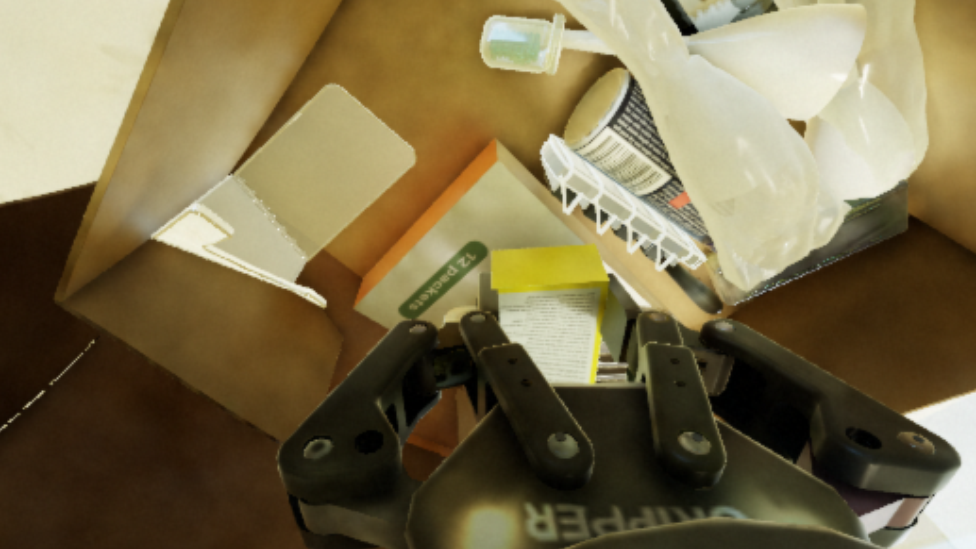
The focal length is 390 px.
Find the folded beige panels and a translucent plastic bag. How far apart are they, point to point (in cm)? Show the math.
Folded beige panels: at (306, 153), depth ≈ 18.4 cm
Translucent plastic bag: at (748, 146), depth ≈ 12.6 cm
Gap in the image plane ≈ 16.9 cm
Depth gap = 18.4 - 12.6 = 5.8 cm
Total distance = √(gap in the image plane² + depth gap²) = √(16.9² + 5.8²) = 17.9 cm
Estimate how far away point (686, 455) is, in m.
0.073
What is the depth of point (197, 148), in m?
0.130
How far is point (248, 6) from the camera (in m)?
0.098
